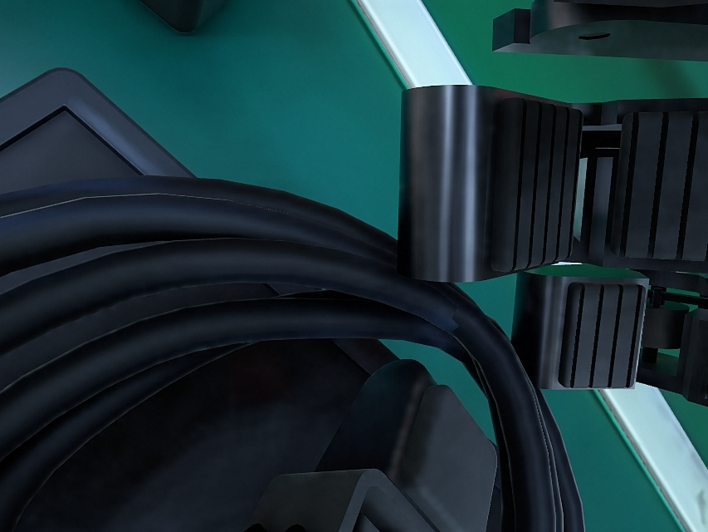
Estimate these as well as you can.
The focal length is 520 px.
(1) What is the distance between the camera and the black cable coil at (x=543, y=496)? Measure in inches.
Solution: 3.3 inches.
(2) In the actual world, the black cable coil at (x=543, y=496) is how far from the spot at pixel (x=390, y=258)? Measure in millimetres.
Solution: 46 millimetres.
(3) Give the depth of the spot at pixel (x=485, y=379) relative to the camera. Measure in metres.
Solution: 0.091 metres.
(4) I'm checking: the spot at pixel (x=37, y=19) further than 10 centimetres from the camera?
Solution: Yes.
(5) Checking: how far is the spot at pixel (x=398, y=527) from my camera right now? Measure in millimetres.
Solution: 71 millimetres.
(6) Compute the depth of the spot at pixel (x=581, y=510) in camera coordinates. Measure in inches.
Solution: 4.1 inches.
